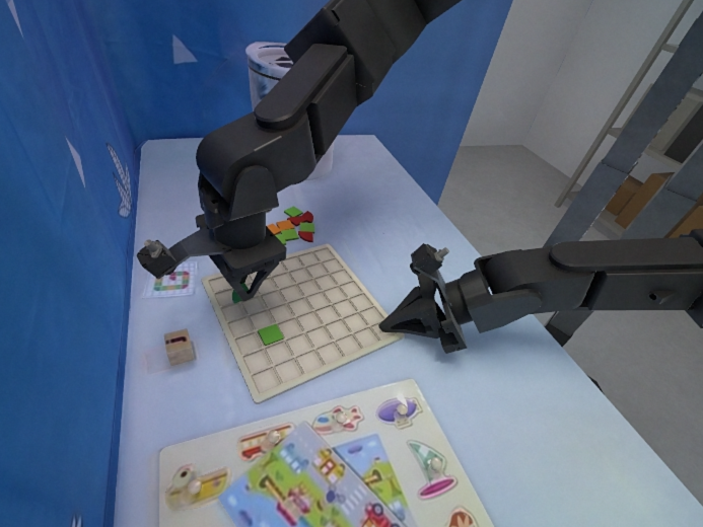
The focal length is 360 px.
Give the depth of the white shape sorter at [255, 62] relative to the camera. (Unit: centimetres) Number only.
65.5

Along the viewing direction, how far away is the wooden letter cube at [178, 347]? (Unit: centimetres) Number only.
41.2

How far is the beige wooden grid board at [325, 335] from me, looking through this camera? (Unit: centimetres) Number only.
48.7

Work out how far the spot at [93, 151] is from the white shape sorter at [255, 62]. (Unit: centimetres) Number only.
32.7

Let me know whether the spot at [93, 151] is farther from the camera than 21 cm. (Y/N)
Y

Say the depth of the spot at [157, 257]. (Unit: centimetres) Number only.
34.3

